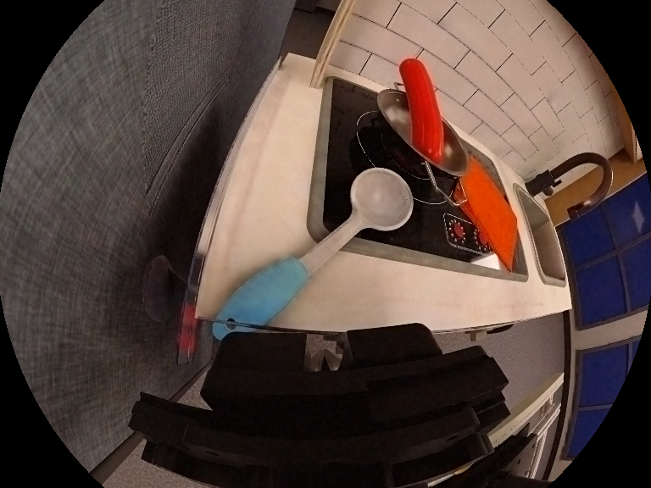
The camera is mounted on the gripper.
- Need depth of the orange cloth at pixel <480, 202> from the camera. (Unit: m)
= 0.190
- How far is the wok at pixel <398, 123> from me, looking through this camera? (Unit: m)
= 0.186
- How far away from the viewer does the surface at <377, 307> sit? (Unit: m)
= 0.122
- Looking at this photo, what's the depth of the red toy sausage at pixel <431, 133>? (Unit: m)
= 0.147
